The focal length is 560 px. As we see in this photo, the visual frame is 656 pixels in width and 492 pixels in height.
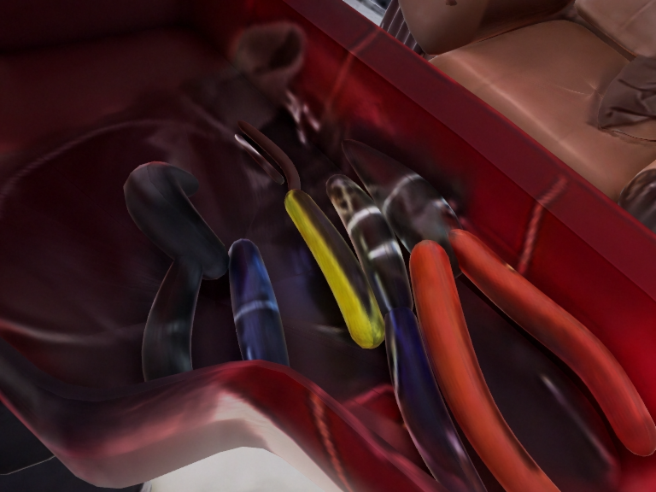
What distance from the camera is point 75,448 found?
13.6 centimetres

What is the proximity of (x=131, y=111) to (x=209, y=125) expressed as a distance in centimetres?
3.6

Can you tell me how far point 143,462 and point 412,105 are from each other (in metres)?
0.16

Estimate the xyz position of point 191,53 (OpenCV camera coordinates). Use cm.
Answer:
(-7.3, -10.3, 30.1)

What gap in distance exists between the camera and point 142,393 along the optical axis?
131 mm

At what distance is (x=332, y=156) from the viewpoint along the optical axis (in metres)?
0.27

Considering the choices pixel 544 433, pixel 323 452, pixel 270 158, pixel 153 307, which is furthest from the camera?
pixel 270 158

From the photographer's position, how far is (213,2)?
11.59 inches

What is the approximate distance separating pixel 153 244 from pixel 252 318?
0.209 feet

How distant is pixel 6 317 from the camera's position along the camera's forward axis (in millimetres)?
186

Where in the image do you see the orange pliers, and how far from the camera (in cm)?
(544,322), 20.2 cm

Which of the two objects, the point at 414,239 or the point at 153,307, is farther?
the point at 414,239

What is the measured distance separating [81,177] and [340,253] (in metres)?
0.11

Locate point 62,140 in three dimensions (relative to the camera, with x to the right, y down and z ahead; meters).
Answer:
(-0.114, -0.045, 0.243)

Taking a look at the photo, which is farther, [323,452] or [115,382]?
[115,382]

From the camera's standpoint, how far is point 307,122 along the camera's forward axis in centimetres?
27.5

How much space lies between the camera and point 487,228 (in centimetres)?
22.1

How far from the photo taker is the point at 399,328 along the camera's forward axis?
200 mm
